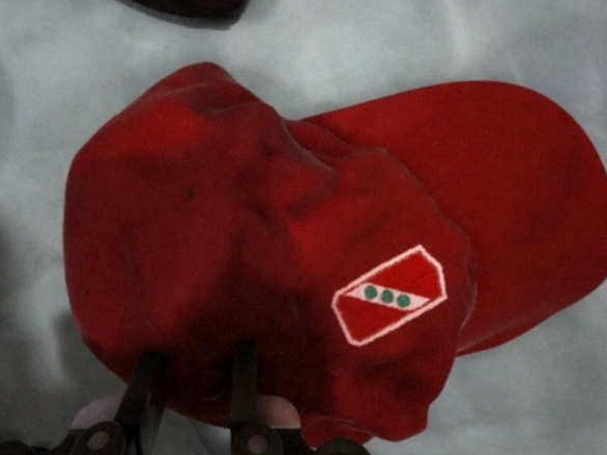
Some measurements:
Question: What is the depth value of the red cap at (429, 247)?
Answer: 16.4 centimeters from the camera.

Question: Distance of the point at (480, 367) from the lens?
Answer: Looks like 24.9 centimeters.

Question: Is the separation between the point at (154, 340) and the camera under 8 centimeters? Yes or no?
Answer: No

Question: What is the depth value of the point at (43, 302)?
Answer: Around 17.0 centimeters.

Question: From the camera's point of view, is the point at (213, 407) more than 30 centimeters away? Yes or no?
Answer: No

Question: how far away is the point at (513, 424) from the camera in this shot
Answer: It's about 26.9 centimeters away.

